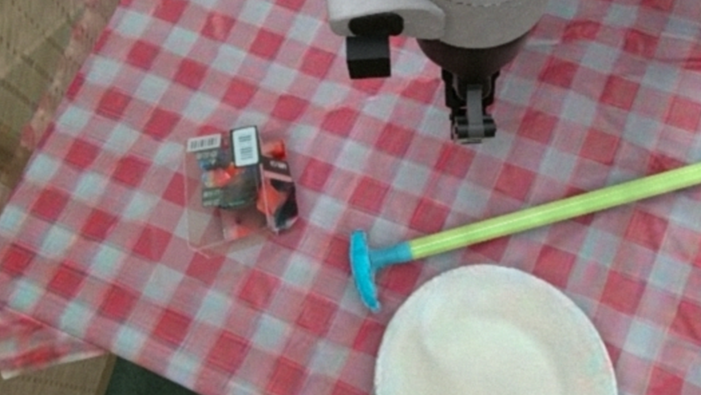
The scene depth at the clear plastic container at pixel x=276, y=164 is 28.5 in.
Measured from the camera, the farther of the surface at x=462, y=367 and the surface at x=407, y=0 is the surface at x=462, y=367.
The z-distance from the camera to the surface at x=34, y=15 is 43.0 in.
The scene depth at the surface at x=499, y=66 is 18.1 in.
Given the surface at x=541, y=281 and the surface at x=66, y=23, the farther one from the lens is the surface at x=66, y=23.
